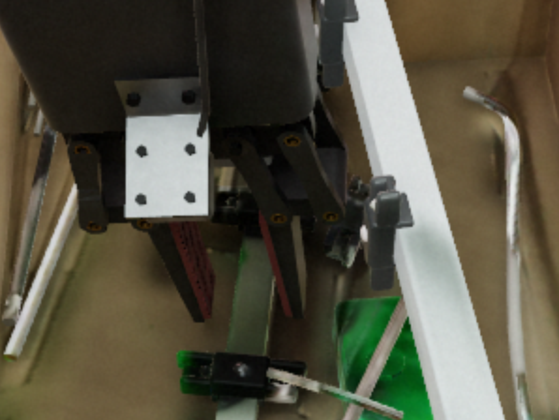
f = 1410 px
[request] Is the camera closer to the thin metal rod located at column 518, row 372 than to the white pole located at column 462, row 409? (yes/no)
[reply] no
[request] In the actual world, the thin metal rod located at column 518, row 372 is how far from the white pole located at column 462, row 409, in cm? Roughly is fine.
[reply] 20 centimetres
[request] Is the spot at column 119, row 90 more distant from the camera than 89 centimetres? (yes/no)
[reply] no
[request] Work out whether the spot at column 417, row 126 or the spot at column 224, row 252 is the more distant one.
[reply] the spot at column 224, row 252
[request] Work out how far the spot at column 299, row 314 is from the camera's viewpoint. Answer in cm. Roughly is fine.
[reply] 59 centimetres
